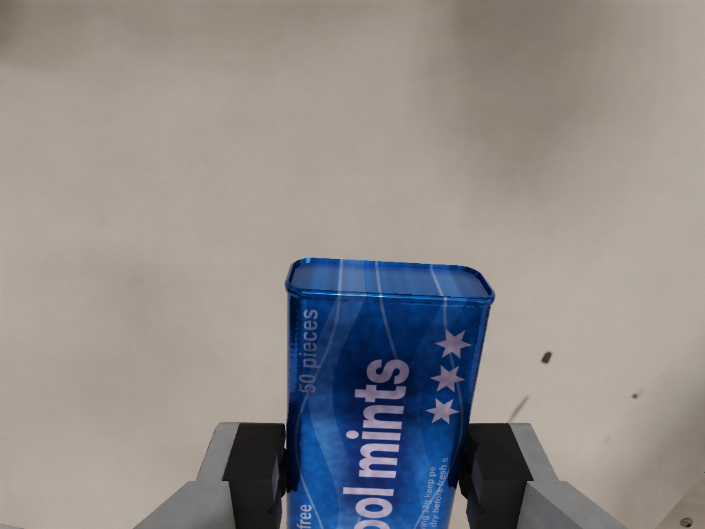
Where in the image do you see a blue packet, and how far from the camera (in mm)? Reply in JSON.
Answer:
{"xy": [376, 378], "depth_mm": 88}

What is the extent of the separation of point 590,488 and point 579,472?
16mm

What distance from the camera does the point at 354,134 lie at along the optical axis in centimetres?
19.3

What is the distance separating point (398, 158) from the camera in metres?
0.197

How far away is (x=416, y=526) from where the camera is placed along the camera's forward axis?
0.103 m

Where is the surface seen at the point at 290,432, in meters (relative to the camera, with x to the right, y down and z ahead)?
(-0.013, 0.035, 0.095)

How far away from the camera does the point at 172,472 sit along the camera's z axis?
0.874ft

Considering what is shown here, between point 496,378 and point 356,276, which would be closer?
point 356,276

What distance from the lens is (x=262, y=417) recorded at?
251mm

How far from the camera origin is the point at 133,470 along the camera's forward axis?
266mm

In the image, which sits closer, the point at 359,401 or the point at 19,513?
the point at 359,401

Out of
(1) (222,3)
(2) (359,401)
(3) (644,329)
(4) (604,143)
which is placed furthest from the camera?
(3) (644,329)

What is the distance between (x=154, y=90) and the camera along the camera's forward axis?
0.186 meters

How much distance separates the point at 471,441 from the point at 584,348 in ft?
0.551

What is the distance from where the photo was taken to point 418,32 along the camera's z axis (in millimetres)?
178

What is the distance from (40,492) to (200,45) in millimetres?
273

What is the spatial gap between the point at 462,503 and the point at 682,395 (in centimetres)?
13.9

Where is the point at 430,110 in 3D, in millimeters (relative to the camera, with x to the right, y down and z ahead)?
(33, -64, 190)
